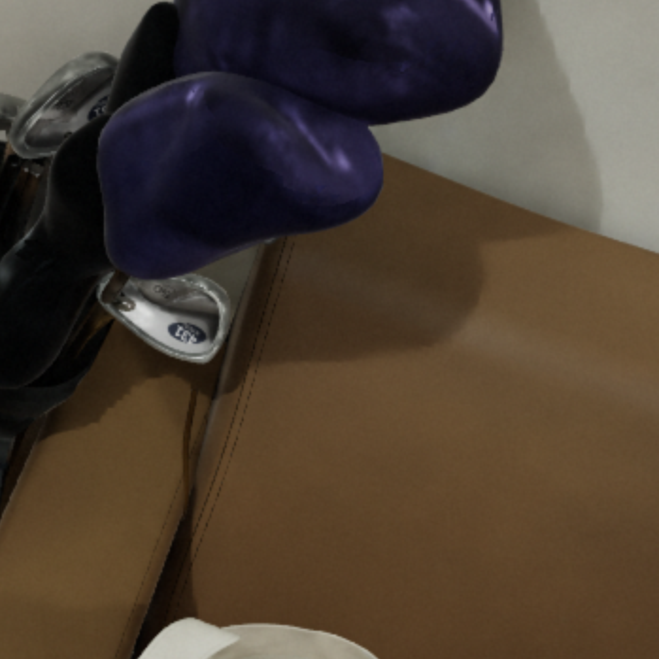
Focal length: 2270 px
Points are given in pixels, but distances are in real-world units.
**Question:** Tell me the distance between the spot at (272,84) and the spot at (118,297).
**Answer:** 222 mm

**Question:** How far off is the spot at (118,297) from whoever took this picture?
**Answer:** 1361 mm

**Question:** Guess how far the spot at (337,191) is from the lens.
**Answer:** 1163 mm

